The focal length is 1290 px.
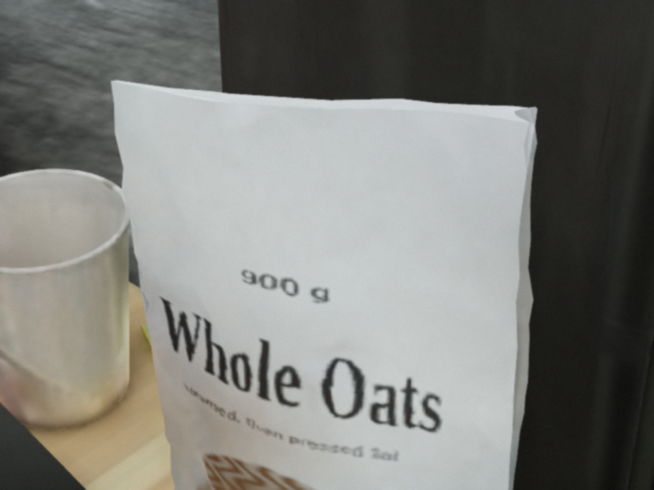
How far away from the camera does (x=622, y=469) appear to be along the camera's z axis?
1034 mm

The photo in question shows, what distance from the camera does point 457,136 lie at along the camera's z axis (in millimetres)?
424

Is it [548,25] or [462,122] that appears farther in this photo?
[548,25]

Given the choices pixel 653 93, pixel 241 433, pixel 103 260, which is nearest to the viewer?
pixel 241 433

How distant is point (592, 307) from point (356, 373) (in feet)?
1.790

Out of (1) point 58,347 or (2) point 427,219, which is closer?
(2) point 427,219

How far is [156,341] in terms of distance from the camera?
1.685ft

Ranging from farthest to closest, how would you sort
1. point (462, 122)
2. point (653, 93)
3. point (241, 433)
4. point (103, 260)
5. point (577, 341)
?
point (577, 341)
point (653, 93)
point (103, 260)
point (241, 433)
point (462, 122)

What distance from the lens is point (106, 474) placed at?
2.292ft

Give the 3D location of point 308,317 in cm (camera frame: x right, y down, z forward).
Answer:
(-0.7, 2.6, 46.0)

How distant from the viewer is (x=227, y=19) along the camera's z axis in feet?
3.418

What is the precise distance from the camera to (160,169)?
0.466 metres

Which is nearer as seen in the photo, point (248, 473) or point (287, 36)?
point (248, 473)

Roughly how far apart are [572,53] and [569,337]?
0.774 ft

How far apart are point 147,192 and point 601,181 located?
51.5 centimetres

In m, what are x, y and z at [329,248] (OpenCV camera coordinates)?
(0.001, 0.001, 0.449)

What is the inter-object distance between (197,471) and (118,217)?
22.5 cm

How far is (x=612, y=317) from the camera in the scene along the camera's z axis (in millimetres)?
969

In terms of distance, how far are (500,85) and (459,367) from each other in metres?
0.510

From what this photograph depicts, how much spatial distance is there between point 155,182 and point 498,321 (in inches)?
5.29

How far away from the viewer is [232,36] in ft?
3.435

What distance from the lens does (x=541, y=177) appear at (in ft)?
3.100

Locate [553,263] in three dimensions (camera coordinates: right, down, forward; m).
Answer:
(0.172, 0.014, 0.975)
